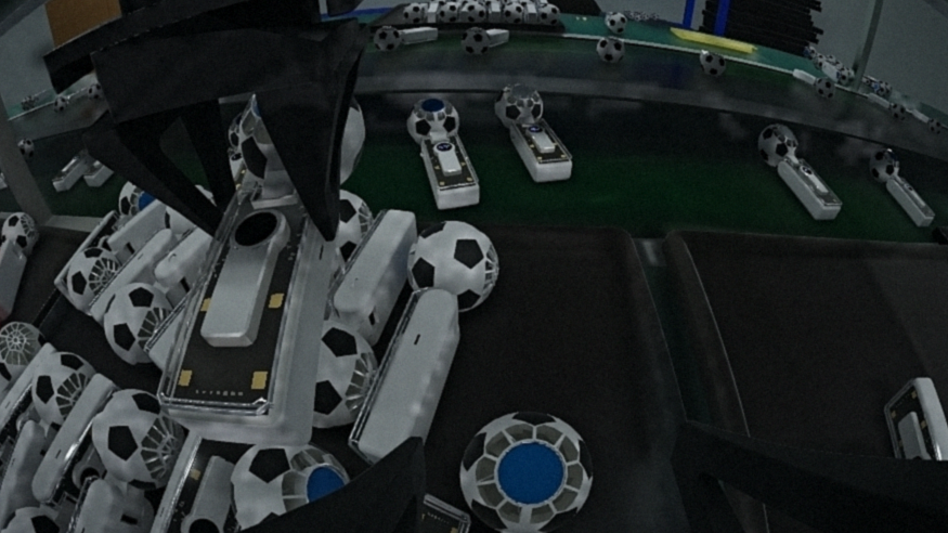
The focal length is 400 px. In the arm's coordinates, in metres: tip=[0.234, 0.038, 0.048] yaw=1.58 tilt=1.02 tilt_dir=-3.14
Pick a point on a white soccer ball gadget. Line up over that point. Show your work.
White soccer ball gadget: at (405, 381)
Going straight down, the gripper lands at: (524, 510)
Offset right in the image ≈ -0.057 m
Offset up in the image ≈ 0.069 m
Image right, in the arm's axes = (cos(yaw), sin(yaw)) = (cos(1.58), sin(1.58)) = (-0.009, 1.000)
Image up, in the arm's axes = (-sin(yaw), cos(yaw)) = (-1.000, -0.009)
Move = offset right * image right + offset up * image up = -0.057 * (-0.009, 1.000) + 0.069 * (-1.000, -0.009) = (-0.068, -0.058) m
Goal = tip + move = (0.234, 0.038) + (-0.068, -0.058) = (0.166, -0.020) m
Length of the move = sqrt((-0.068)^2 + (-0.058)^2) = 0.089 m
Lined up to begin with (within 0.02 m)? 0.089 >= 0.02, so no
